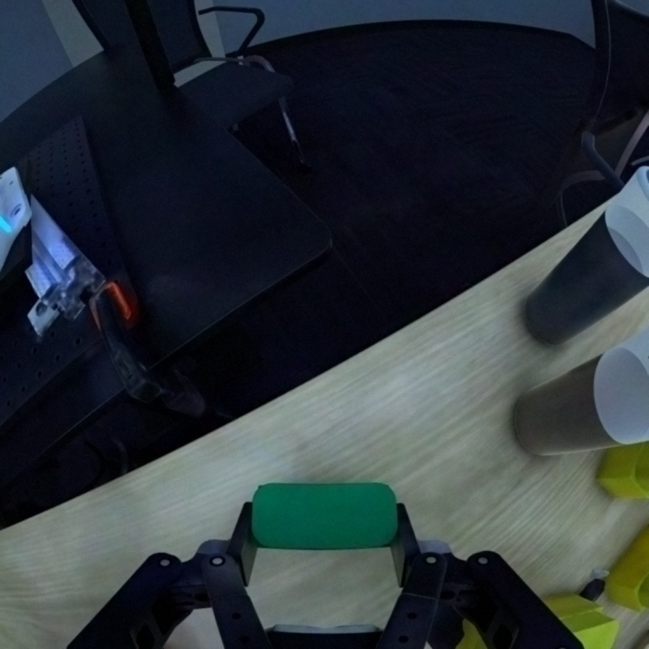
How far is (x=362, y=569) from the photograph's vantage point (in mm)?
161

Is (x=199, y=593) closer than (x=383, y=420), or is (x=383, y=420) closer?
(x=199, y=593)

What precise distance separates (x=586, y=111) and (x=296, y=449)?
73.1cm

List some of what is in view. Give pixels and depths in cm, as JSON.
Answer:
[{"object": "sauce bottle", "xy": [599, 405], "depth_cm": 11.0}, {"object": "chair", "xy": [244, 89], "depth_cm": 85.7}, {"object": "green toy block", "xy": [330, 520], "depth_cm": 11.9}]

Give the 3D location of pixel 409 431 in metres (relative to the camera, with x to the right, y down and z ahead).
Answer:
(0.052, 0.066, 0.193)

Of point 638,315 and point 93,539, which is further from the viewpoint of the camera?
point 638,315

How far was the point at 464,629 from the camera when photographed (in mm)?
124

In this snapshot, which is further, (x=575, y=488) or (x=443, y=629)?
(x=575, y=488)

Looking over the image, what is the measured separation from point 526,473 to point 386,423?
10.4 cm

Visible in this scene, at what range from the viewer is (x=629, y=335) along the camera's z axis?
208 mm

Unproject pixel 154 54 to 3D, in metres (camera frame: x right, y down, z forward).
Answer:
(-0.245, -0.391, 0.328)

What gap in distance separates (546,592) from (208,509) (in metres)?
0.24

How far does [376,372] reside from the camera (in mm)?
209

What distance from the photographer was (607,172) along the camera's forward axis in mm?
386

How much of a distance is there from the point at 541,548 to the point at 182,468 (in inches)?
9.65

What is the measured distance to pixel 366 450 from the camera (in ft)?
0.62

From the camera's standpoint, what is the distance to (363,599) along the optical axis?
15.3 centimetres

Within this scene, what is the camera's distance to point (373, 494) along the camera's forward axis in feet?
0.41
